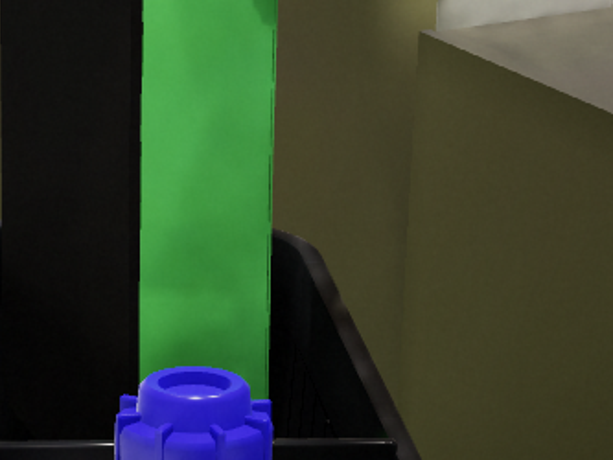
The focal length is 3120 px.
**From this vantage point, how far off is the surface at [319, 374]?**
476 millimeters from the camera.

**Please report the distance between the lens and the surface at [278, 392].**
About 507 millimeters from the camera.

**What's the distance from my viewpoint to the surface at [177, 403]?**
The depth is 378 millimeters.

**I need to know if the surface at [282, 389] is closer than 400 millimeters to the camera. Return a boolean.**
false

**In this picture, how far from the camera is the surface at [352, 407]?**
Maybe 450 millimeters.

**The surface at [50, 201] is how far from the camera?**
I'd say 444 millimeters.

